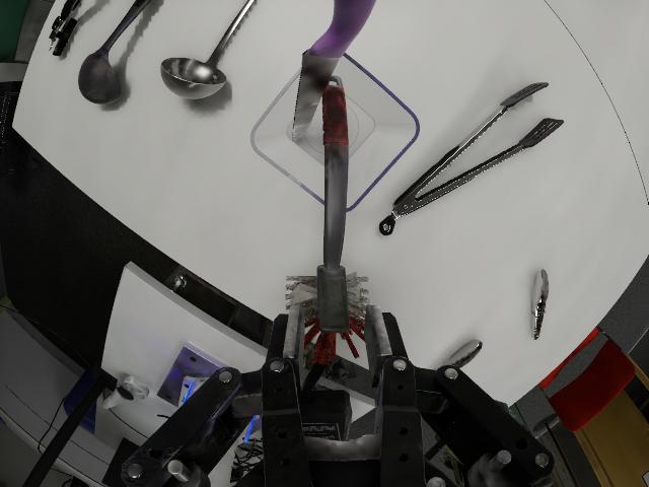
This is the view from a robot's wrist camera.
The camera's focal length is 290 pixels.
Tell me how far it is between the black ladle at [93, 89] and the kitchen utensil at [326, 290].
416 mm
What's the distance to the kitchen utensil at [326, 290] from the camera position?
225 mm
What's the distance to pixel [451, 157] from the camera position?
351 mm
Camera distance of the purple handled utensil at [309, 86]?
218 mm
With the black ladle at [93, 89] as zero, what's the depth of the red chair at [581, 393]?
640 mm
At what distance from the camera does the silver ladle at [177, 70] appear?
300 mm
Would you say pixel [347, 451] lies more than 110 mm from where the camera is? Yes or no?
no
